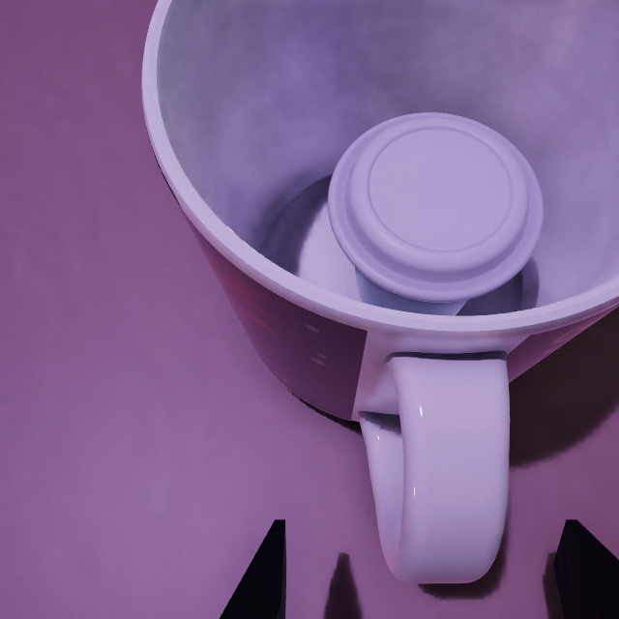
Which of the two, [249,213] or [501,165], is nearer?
[501,165]

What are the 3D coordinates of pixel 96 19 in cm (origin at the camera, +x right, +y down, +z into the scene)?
(-6.0, -8.1, 19.3)

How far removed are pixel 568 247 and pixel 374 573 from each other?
0.07 m

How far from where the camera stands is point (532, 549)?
141 mm

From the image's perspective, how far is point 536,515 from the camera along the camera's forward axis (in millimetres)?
143

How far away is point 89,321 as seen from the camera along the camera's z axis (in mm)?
160

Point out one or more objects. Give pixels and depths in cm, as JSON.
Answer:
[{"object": "small container", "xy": [425, 246], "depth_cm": 11.5}]

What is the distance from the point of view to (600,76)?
11.7 cm

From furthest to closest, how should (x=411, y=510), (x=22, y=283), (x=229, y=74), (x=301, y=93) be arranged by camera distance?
(x=22, y=283) > (x=301, y=93) > (x=229, y=74) > (x=411, y=510)

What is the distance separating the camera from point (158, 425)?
5.94 inches

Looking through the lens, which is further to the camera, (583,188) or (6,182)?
(6,182)

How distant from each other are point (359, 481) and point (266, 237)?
0.193ft

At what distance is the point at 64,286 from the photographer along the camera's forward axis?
163mm

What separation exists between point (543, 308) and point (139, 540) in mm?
101

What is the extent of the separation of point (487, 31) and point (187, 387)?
95 millimetres

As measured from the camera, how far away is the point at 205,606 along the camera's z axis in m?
0.14

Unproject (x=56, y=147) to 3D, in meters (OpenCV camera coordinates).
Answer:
(-0.065, -0.042, 0.178)

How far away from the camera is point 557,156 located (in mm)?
136
